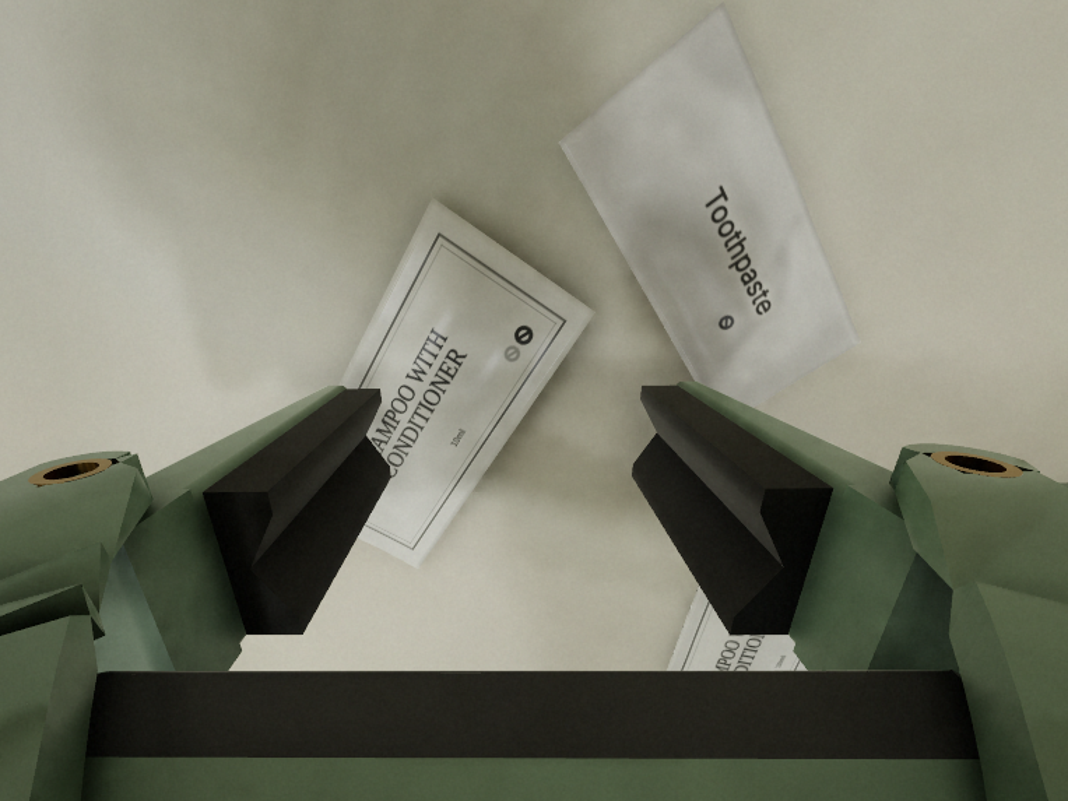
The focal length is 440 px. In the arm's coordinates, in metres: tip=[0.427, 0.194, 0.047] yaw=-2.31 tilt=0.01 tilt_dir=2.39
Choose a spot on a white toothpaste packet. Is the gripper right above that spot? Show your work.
White toothpaste packet: pixel (709, 266)
Going straight down, the gripper lands at: (509, 405)
Offset right in the image ≈ 0.049 m
Offset up in the image ≈ 0.034 m
Image right, in the arm's axes = (cos(yaw), sin(yaw)) = (cos(-2.31), sin(-2.31)) = (-0.674, -0.739)
Image up, in the arm's axes = (-sin(yaw), cos(yaw)) = (0.739, -0.674)
Move = offset right · image right + offset up · image up = 0.049 · (-0.674, -0.739) + 0.034 · (0.739, -0.674) = (-0.008, -0.059) m
New position = tip + move = (0.427, 0.194) + (-0.008, -0.059) = (0.419, 0.135) m
Length of the move = √((-0.008)² + (-0.059)²) = 0.060 m
Lined up (within 0.02 m)? 0.060 ≥ 0.02, so no
